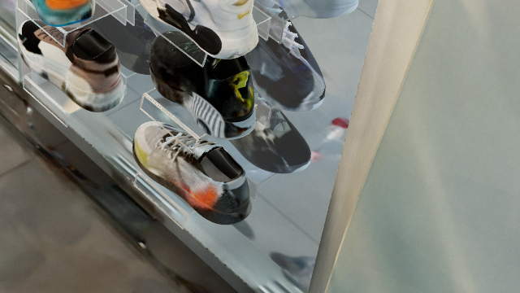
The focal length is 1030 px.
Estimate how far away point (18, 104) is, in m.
2.054
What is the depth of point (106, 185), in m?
1.925
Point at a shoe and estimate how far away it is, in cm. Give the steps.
Position in the image: (200, 181)
Endpoints: (176, 194), (215, 142)
Apparent size = √((215 - 176)² + (194 - 142)²) = 65 px
True size ≈ 10.3 cm
Depth = focal length · true size / apparent size = 1030 · 10.3 / 65 = 163.2 cm
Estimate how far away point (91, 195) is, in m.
1.903
